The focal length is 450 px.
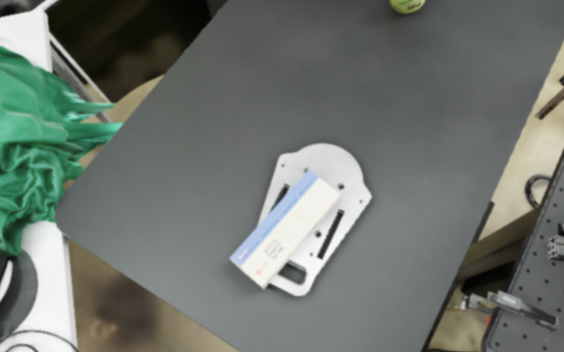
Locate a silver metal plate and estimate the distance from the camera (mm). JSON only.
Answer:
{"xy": [337, 161], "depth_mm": 855}

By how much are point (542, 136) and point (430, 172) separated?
1113mm

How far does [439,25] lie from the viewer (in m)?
0.979

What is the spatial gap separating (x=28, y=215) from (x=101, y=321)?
79.7 centimetres

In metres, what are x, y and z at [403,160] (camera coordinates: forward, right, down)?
(0.874, 0.239, -0.031)

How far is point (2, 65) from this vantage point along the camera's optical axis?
91.3 centimetres

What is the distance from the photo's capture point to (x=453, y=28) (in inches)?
38.36

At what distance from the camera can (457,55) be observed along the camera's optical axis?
95.1cm

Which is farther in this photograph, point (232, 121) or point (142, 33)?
point (142, 33)

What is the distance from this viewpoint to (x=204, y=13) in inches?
71.43

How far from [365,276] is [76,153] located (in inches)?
23.90

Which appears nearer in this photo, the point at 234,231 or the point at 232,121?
the point at 234,231

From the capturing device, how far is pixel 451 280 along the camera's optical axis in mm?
793

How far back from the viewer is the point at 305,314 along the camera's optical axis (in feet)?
2.578

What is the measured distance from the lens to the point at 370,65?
950 millimetres

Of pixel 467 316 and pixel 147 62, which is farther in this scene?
pixel 147 62

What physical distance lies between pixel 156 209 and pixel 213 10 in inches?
35.83

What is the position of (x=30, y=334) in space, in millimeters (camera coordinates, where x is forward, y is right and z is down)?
(819, -427, 270)
